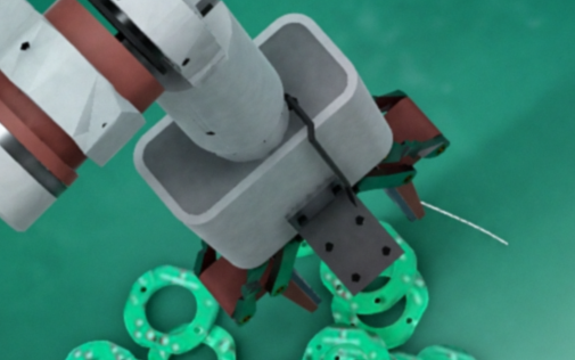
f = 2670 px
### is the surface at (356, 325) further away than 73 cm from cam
Yes

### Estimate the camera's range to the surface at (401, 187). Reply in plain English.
It's roughly 113.2 cm from the lens.

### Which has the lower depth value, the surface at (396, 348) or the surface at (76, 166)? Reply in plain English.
It looks like the surface at (76, 166) is nearer.

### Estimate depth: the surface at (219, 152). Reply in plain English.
The surface at (219, 152) sits about 97.1 cm away.

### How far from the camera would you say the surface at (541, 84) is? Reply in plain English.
I'd say 121.4 cm.

